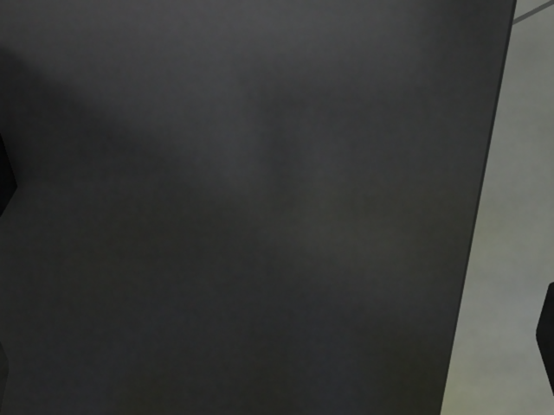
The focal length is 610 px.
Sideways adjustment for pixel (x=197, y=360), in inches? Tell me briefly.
Maybe 1.6 in to the left.
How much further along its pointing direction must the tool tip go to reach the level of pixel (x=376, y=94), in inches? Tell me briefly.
It's 6.9 in.
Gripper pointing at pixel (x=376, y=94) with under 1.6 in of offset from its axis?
No
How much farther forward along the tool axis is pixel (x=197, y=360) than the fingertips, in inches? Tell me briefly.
About 6.9 in along the axis.
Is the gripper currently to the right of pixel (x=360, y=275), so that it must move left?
No
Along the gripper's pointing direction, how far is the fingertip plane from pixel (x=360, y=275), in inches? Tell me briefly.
6.9 in ahead.
